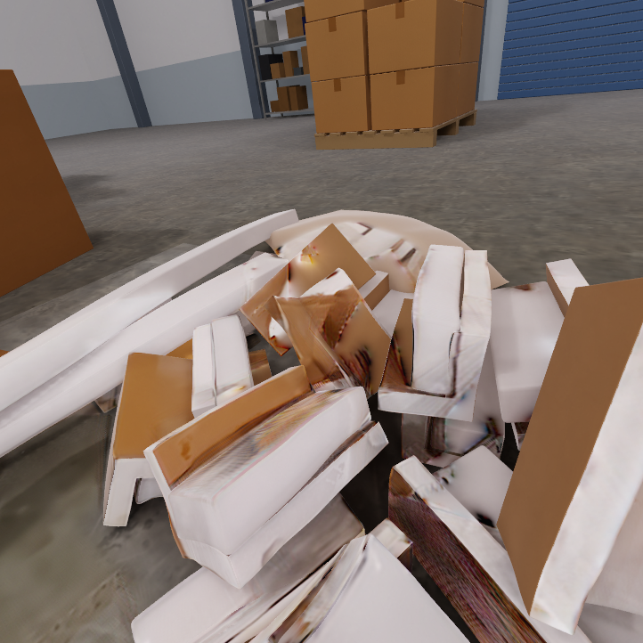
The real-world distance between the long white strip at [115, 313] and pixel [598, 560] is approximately 75 centimetres.
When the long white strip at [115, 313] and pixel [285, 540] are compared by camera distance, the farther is the long white strip at [115, 313].
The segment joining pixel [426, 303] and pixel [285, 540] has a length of 28 centimetres.
